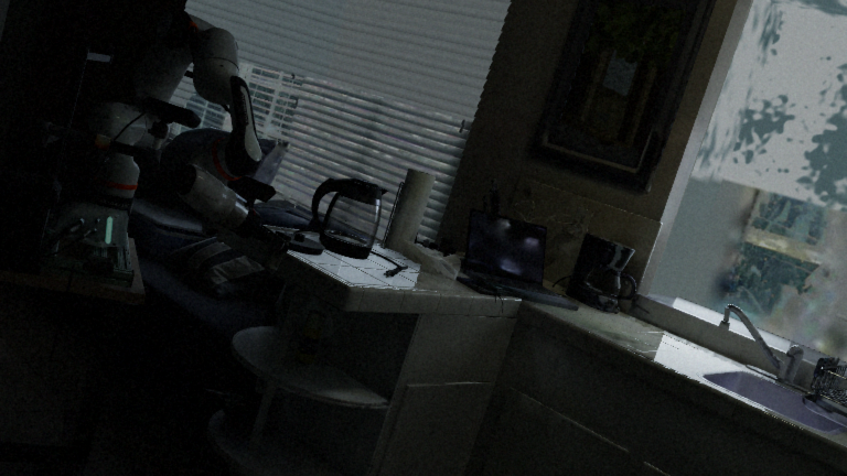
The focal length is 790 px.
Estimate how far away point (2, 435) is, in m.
2.562
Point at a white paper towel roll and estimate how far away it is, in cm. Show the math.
Location: (407, 224)
Edges: (392, 252), (422, 172)
Apparent span = sqrt((422 - 392)^2 + (252 - 172)^2) = 85 px
Real span: about 28.8 cm
Depth = focal length * real span / apparent span = 790 * 28.8 / 85 = 267.7 cm
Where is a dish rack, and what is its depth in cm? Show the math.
Location: (836, 406)
Edges: (824, 358), (824, 416)
Apparent span = 416 - 358 = 58 px
Real span: about 16.8 cm
Depth = focal length * real span / apparent span = 790 * 16.8 / 58 = 228.8 cm
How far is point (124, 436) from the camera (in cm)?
279.9
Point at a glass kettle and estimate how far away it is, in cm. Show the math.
Location: (349, 211)
Edges: (335, 253), (354, 177)
Apparent span = sqrt((354 - 335)^2 + (253 - 177)^2) = 78 px
Real span: about 23.1 cm
Depth = focal length * real span / apparent span = 790 * 23.1 / 78 = 234.0 cm
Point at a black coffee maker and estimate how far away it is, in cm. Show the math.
Location: (603, 285)
Edges: (594, 308), (617, 242)
Apparent span = sqrt((617 - 594)^2 + (308 - 242)^2) = 70 px
Real span: about 24.8 cm
Depth = focal length * real span / apparent span = 790 * 24.8 / 70 = 279.9 cm
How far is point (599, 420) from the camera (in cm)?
230.8
